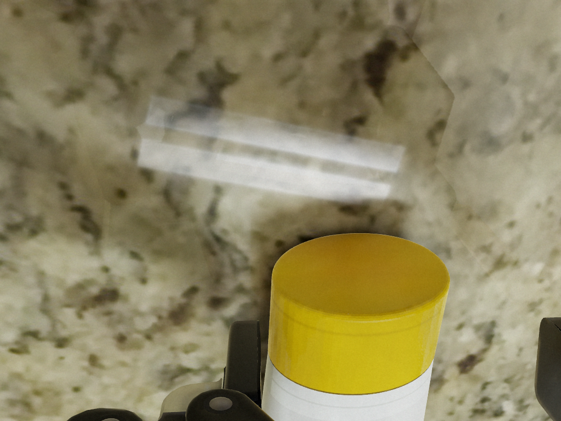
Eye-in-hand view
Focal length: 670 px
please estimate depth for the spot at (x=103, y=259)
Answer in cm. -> 17
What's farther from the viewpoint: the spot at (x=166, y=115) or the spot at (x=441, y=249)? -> spot at (x=441, y=249)
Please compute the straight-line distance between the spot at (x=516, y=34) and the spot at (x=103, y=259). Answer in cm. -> 11
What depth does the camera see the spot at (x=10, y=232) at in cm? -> 16
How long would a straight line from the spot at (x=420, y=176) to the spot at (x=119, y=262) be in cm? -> 8
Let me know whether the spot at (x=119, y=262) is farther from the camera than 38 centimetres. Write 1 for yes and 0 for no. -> 0
